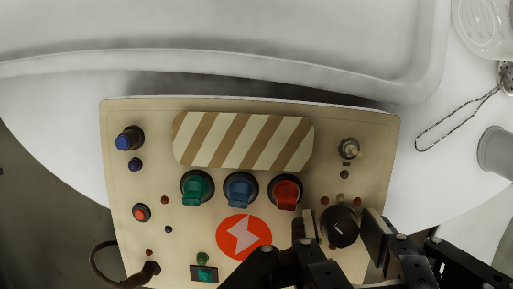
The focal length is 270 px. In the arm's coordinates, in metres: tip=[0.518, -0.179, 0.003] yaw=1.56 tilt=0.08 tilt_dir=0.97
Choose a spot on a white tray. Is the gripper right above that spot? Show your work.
White tray: pixel (279, 9)
Spot straight below the gripper: (334, 218)
Offset right in the picture: about -0.034 m
Offset up in the picture: about 0.136 m
Picture right, in the arm's axes = (cos(yaw), sin(yaw)) = (cos(1.56), sin(1.56)) = (0.011, 1.000)
Picture up, in the arm's axes = (-sin(yaw), cos(yaw)) = (-1.000, 0.011)
Move = offset right * picture right + offset up * picture up = -0.034 * (0.011, 1.000) + 0.136 * (-1.000, 0.011) = (-0.136, -0.033) m
Target = tip + move = (0.518, -0.179) + (-0.136, -0.033) = (0.382, -0.212) m
Length of the move = sqrt((-0.136)^2 + (-0.033)^2) = 0.140 m
Lined up (within 0.02 m)? 0.140 >= 0.02, so no
